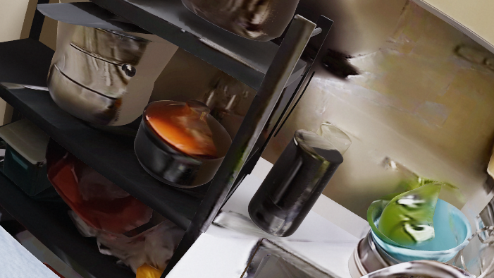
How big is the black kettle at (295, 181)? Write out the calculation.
Real span: about 28.0 cm
Opposite edges: (263, 230), (324, 138)
Span in the image = sqrt((324 - 263)^2 + (230 - 138)^2) = 110 px
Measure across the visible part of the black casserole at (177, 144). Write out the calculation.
Real span: about 22.1 cm
Opposite edges: (160, 180), (200, 100)
Span in the image = sqrt((200 - 160)^2 + (180 - 100)^2) = 89 px
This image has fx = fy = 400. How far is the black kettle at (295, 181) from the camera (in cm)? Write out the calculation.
Distance from the camera = focal length * real span / span in the image = 400 * 28.0 / 110 = 101.8 cm
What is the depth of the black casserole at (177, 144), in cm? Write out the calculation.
Distance from the camera = focal length * real span / span in the image = 400 * 22.1 / 89 = 99.3 cm
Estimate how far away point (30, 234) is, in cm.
159.2
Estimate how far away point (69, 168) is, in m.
1.17
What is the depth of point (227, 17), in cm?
74.9
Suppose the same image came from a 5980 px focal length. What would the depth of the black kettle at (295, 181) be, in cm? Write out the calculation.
Distance from the camera = focal length * real span / span in the image = 5980 * 28.0 / 110 = 1522.2 cm
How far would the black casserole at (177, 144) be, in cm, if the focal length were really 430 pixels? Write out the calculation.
Distance from the camera = focal length * real span / span in the image = 430 * 22.1 / 89 = 106.8 cm
